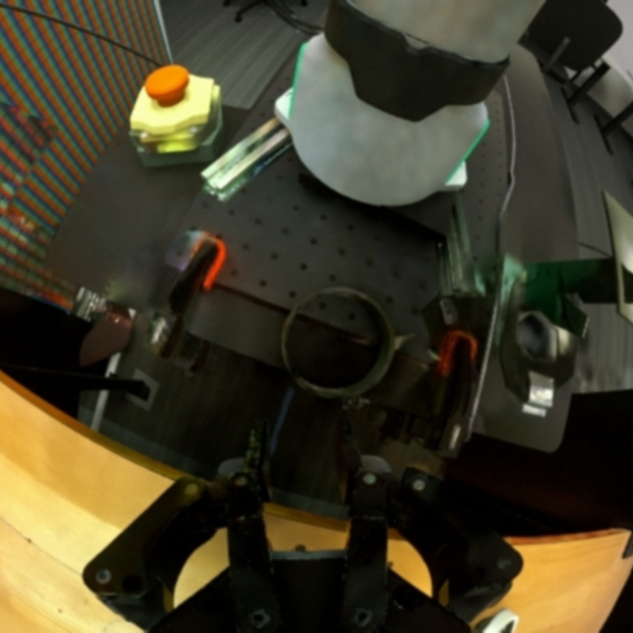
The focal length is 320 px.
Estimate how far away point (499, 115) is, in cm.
33.9
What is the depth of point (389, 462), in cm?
104.4
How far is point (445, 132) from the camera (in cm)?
17.2
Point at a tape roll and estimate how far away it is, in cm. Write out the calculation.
Location: (383, 325)
Endpoints: (294, 307), (380, 379)
Size in the image = √((380 - 294)² + (379 - 307)²) = 112 px
True size ≈ 8.3 cm
Distance from the camera = focal length · true size / size in the image = 320 · 8.3 / 112 = 23.7 cm
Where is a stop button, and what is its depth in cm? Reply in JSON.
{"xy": [180, 98], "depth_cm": 23.4}
